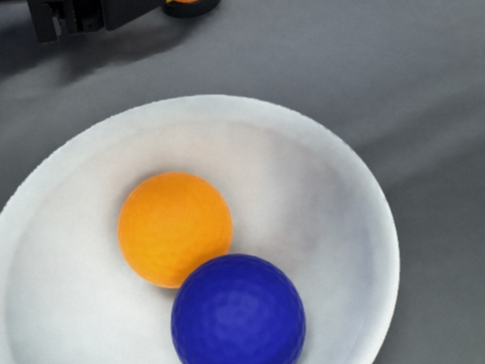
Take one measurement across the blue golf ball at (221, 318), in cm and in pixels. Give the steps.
Real span ≈ 3.7 cm
Endpoints: (171, 318), (305, 318)
Span in the image = 305 - 171 = 134 px
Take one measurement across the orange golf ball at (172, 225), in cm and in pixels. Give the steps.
Real span ≈ 3.7 cm
Endpoints: (125, 260), (219, 192)
Span in the image = √((219 - 125)² + (260 - 192)²) = 116 px
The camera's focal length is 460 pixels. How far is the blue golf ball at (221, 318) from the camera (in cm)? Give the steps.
Distance = focal length · real span / span in the image = 460 · 3.7 / 134 = 12.7 cm
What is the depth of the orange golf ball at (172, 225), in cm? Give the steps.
Distance = focal length · real span / span in the image = 460 · 3.7 / 116 = 14.7 cm
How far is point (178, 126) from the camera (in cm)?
16.5
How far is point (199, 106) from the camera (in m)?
0.160
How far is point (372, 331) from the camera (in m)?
0.103
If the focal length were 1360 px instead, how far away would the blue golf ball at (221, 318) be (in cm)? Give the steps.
Distance = focal length · real span / span in the image = 1360 · 3.7 / 134 = 37.6 cm
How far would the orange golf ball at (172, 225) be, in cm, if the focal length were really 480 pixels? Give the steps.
Distance = focal length · real span / span in the image = 480 · 3.7 / 116 = 15.3 cm
